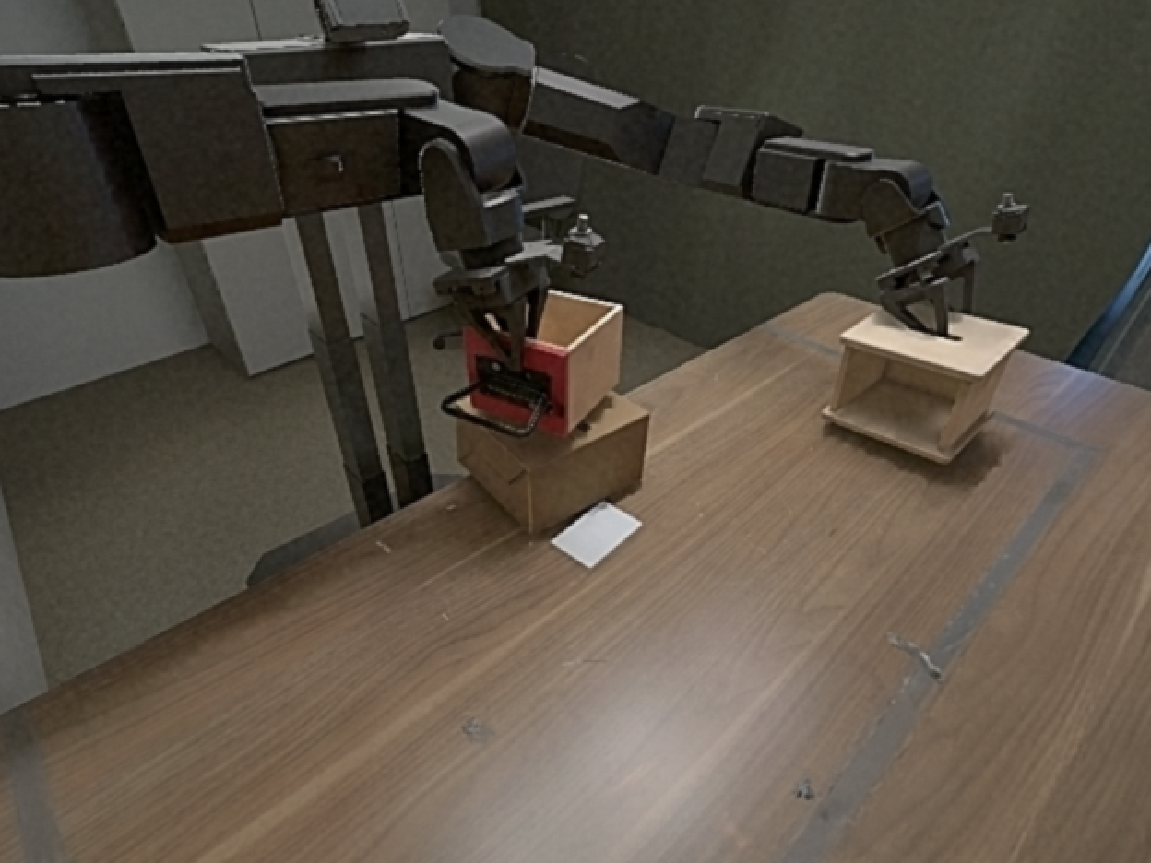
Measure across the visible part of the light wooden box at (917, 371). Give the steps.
Actual span ≈ 19.8 cm
Opposite edges: (839, 342), (992, 399)
Apparent span = √((992 - 839)² + (399 - 342)²) = 163 px
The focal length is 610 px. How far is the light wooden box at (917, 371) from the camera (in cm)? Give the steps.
Depth = focal length × actual span / apparent span = 610 × 19.8 / 163 = 74.1 cm
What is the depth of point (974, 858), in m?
0.402
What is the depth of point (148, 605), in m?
1.677
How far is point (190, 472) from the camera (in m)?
2.134
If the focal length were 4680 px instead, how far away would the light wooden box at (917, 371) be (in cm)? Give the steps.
Depth = focal length × actual span / apparent span = 4680 × 19.8 / 163 = 568.5 cm
